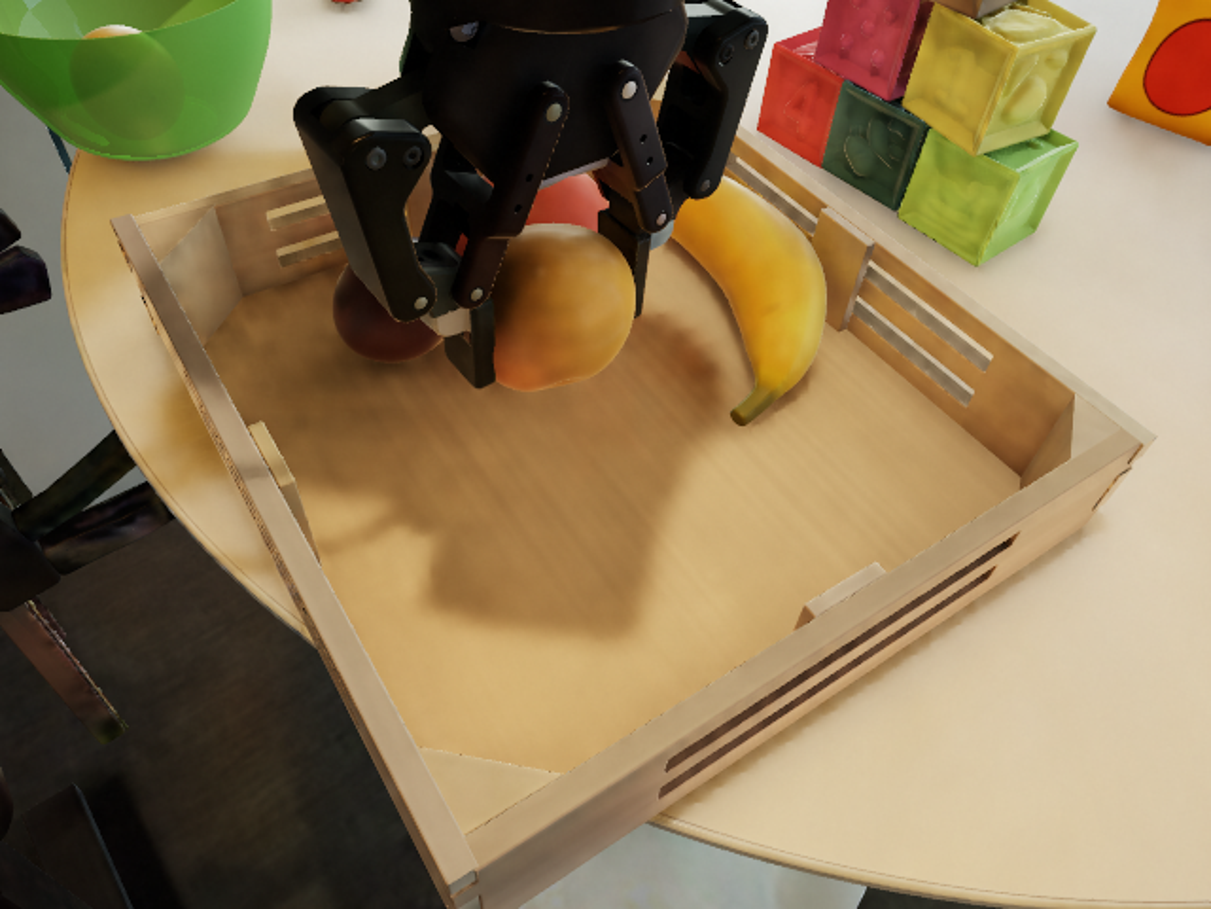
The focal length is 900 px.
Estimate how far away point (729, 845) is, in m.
0.275
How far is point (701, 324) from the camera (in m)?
0.420
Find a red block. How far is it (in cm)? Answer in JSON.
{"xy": [797, 124], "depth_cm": 52.7}
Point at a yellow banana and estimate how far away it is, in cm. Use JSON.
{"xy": [786, 302], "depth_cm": 38.2}
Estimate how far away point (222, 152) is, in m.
0.499
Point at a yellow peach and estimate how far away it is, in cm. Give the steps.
Position in the image: (570, 302)
Opposite edges: (562, 223), (562, 385)
Size in the image = 385 - 223 = 162 px
Real size ≈ 5.5 cm
Distance = focal length * real size / size in the image = 900 * 5.5 / 162 = 30.6 cm
